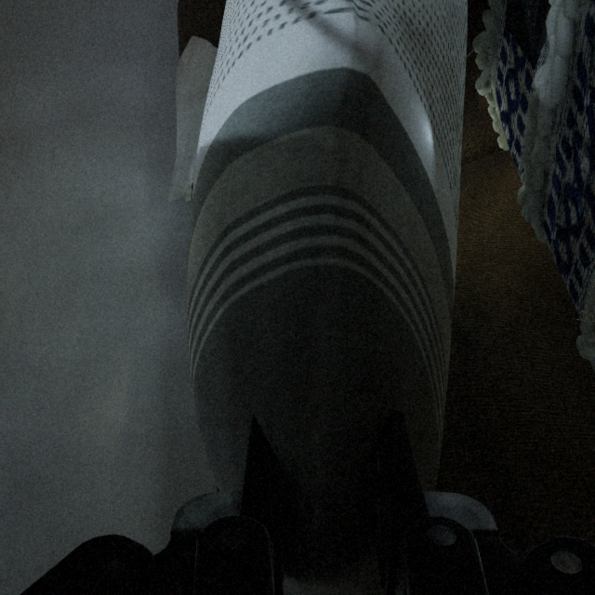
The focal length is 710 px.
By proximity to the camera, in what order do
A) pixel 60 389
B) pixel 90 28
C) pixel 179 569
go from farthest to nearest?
pixel 90 28
pixel 60 389
pixel 179 569

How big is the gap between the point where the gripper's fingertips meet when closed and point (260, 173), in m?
0.082

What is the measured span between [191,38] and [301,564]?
1052 mm

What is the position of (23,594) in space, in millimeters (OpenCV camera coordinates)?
(-40, 44, 104)

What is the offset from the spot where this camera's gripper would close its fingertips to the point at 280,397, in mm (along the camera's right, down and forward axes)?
(-10, -13, -13)

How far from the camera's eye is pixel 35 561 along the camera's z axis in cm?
79.6

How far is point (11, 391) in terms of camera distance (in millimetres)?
934

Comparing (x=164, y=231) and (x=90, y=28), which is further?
(x=90, y=28)

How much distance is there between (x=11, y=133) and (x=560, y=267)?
108.2cm

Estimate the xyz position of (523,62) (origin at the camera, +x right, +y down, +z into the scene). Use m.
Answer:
(0.159, -0.165, 0.499)

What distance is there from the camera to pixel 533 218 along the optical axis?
513 millimetres

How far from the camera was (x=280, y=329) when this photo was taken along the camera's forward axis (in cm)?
16.1

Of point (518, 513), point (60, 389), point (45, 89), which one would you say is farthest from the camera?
point (45, 89)

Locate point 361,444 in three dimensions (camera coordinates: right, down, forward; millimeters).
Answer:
(13, 29, 140)

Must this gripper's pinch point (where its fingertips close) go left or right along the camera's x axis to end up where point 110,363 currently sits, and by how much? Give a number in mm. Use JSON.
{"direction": "left", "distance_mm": 261}

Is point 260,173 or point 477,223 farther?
point 477,223

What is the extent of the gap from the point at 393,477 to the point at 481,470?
36.5 centimetres

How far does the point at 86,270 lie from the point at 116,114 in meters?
0.379

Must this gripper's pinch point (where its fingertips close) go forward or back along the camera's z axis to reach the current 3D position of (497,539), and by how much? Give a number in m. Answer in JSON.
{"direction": "back", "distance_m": 0.039}

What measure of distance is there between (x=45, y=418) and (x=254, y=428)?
2.734 feet

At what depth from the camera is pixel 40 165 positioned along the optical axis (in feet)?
3.991

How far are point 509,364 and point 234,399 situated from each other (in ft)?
1.305

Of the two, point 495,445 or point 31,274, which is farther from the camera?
point 31,274

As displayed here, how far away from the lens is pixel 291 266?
17.2cm

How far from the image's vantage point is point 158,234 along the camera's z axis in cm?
111.6

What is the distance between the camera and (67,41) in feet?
4.779

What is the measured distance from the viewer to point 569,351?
1.763ft
